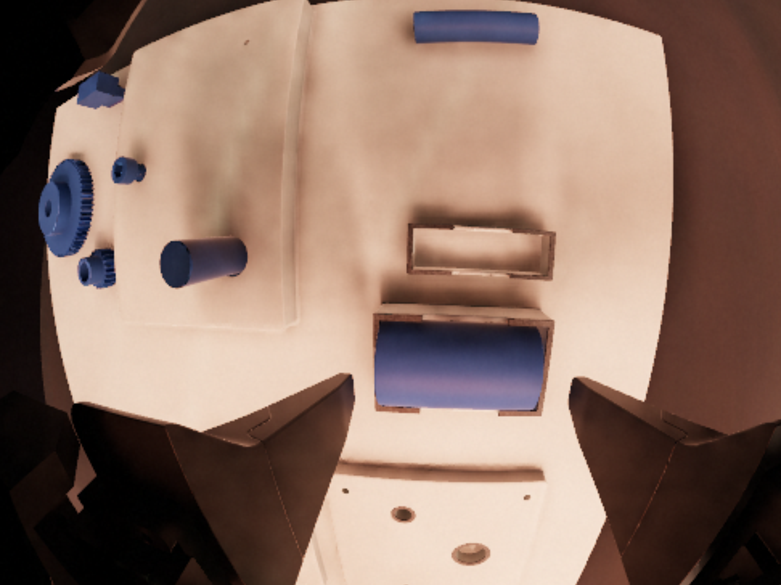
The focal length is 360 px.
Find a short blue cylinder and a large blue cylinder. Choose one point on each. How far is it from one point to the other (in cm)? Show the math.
Short blue cylinder: at (177, 259), depth ≈ 9.3 cm
Large blue cylinder: at (516, 373), depth ≈ 11.6 cm
Offset across the image ≈ 11.7 cm
Depth offset = 11.6 - 9.3 = 2.3 cm
Straight-line distance = √(offset across the image² + depth offset²) = √(11.7² + 2.3²) = 11.9 cm
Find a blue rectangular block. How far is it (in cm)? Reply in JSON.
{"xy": [106, 89], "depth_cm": 10.0}
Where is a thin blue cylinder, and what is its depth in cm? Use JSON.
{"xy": [431, 24], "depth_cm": 10.3}
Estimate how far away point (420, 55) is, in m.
0.12
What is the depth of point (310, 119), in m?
0.13
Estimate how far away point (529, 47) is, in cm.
11.6
